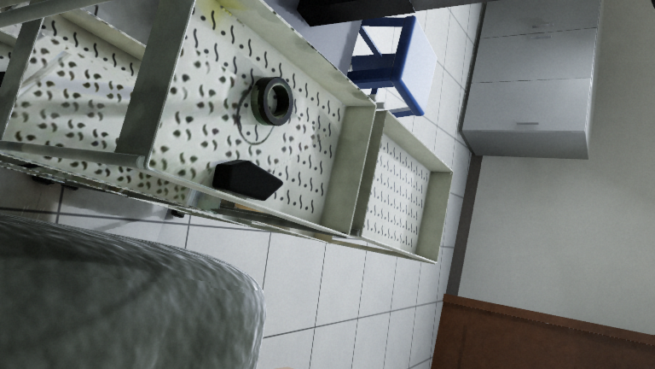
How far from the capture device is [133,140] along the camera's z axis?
1.265 feet

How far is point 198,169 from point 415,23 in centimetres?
147.2

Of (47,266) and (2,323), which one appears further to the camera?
(47,266)

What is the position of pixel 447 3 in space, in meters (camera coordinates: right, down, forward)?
(0.311, -0.469, 1.236)

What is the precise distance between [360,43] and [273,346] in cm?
140.9

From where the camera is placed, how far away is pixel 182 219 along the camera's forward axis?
1.43 m

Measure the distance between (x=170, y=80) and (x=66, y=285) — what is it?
1.674ft

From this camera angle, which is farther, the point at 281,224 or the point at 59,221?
the point at 59,221

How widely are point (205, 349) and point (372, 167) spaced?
0.56 metres

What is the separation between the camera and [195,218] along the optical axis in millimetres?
1478

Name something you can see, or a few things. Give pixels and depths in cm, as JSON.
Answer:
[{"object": "tape roll", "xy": [263, 113], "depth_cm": 52.0}, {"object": "black block", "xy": [239, 172], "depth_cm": 48.7}]

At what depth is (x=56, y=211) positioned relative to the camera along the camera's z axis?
111.8 centimetres

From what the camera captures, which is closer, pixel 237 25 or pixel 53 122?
pixel 237 25

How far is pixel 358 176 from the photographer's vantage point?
0.65m

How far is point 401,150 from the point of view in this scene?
2.834 ft

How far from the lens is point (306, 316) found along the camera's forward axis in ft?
6.68

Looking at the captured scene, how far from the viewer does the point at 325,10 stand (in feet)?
4.56

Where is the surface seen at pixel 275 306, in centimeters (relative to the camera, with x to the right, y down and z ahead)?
(-20.1, 47.3, 185.0)
